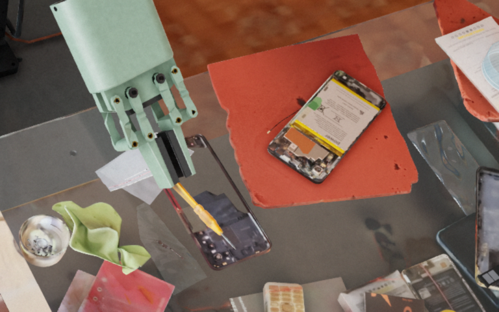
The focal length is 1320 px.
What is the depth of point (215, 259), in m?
1.368
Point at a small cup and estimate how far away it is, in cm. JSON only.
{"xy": [52, 231], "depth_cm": 133.4}
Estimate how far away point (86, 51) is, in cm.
125.4
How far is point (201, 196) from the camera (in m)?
1.411
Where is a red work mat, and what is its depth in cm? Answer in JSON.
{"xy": [249, 106], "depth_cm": 149.8}
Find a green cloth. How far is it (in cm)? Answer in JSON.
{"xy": [97, 241], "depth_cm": 133.0}
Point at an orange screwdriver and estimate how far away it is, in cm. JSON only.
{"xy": [191, 201], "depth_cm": 131.7}
